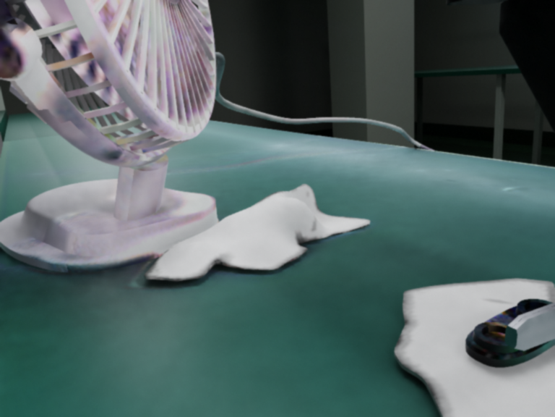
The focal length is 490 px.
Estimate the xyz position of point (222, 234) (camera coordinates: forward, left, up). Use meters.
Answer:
(0.244, 0.027, -0.013)

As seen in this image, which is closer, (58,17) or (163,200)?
(58,17)

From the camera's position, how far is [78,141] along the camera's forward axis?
18.6cm

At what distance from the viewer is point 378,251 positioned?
0.23 m

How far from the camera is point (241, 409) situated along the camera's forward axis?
0.13 meters

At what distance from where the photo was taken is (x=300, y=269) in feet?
0.71

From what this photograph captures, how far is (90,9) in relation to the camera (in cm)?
15.1

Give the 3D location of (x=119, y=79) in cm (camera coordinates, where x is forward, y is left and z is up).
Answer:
(16.7, 5.4, 4.4)

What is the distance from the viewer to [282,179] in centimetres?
40.0

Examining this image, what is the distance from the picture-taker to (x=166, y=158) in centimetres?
24.7

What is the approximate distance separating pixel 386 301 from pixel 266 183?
0.22 metres

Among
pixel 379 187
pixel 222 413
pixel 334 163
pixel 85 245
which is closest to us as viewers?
pixel 222 413

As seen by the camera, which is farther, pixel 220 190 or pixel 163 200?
pixel 220 190

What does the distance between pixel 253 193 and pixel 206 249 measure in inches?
5.56

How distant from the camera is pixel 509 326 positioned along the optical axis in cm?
9.4

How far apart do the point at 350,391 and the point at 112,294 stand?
116 mm

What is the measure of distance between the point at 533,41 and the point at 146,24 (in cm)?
13.9
